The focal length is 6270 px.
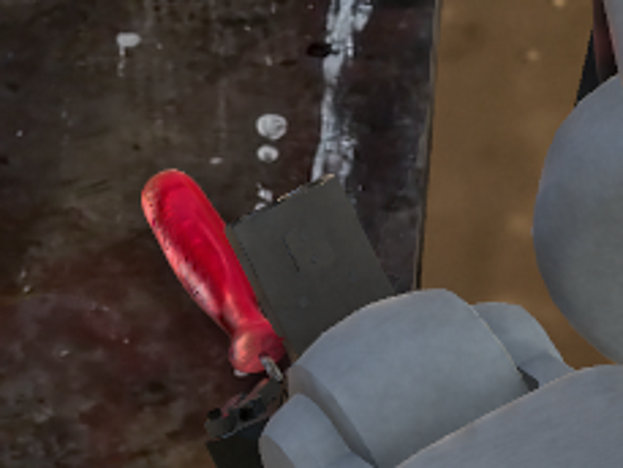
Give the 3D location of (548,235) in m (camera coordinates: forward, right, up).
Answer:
(2.139, 0.081, 0.000)

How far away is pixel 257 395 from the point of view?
2203 millimetres

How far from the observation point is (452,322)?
1990 mm

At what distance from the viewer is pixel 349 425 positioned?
1.98m

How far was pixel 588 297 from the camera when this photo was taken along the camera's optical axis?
2150 mm

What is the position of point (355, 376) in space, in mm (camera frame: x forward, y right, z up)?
(1981, 14, -45)

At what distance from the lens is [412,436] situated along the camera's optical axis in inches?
77.56

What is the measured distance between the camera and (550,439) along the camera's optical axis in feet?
6.20

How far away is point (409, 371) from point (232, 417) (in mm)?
237

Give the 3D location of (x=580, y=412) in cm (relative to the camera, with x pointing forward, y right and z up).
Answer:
(190.0, 8.2, -5.4)

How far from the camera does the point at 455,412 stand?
197.2 centimetres

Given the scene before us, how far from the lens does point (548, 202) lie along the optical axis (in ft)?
7.00

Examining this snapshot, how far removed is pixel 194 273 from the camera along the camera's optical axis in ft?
7.67
